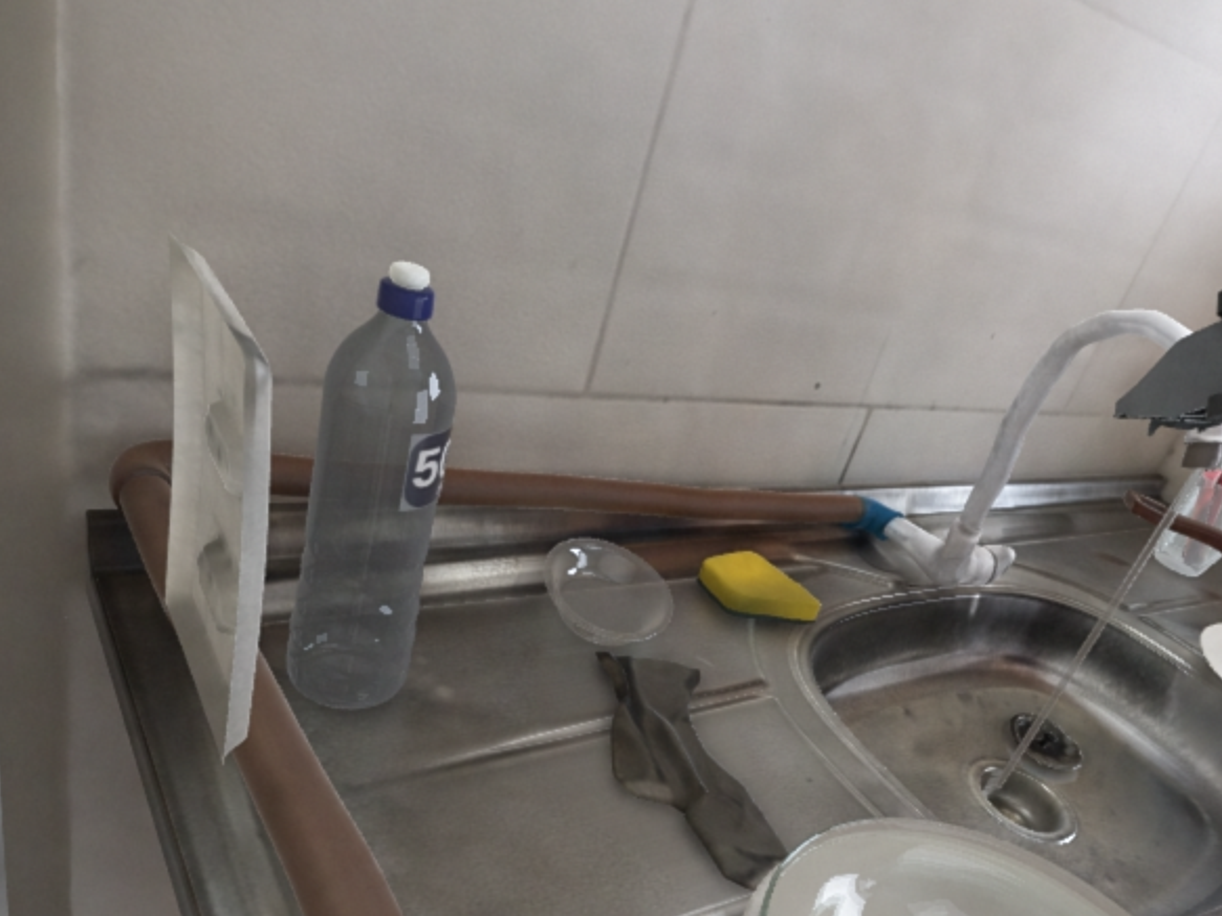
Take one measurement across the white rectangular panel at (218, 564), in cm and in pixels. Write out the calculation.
True span ≈ 13.3 cm
Edge pixels: (217, 746), (220, 285)
Span in the image = √((220 - 217)² + (746 - 285)²) = 461 px
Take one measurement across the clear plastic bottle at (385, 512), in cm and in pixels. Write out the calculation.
True span ≈ 5.9 cm
Edge pixels: (308, 502), (433, 519)
Span in the image = √((433 - 308)² + (519 - 502)²) = 126 px
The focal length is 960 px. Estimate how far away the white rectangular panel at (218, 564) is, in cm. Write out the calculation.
Distance from the camera = focal length × true span / span in the image = 960 × 13.3 / 461 = 27.7 cm
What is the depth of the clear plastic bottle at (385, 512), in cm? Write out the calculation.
Distance from the camera = focal length × true span / span in the image = 960 × 5.9 / 126 = 45.0 cm
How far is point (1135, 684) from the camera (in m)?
0.919
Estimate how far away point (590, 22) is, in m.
0.533
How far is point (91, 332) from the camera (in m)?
0.486
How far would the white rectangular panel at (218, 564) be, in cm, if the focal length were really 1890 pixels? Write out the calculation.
Distance from the camera = focal length × true span / span in the image = 1890 × 13.3 / 461 = 54.5 cm
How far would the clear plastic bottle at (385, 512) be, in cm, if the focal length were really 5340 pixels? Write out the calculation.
Distance from the camera = focal length × true span / span in the image = 5340 × 5.9 / 126 = 250.0 cm
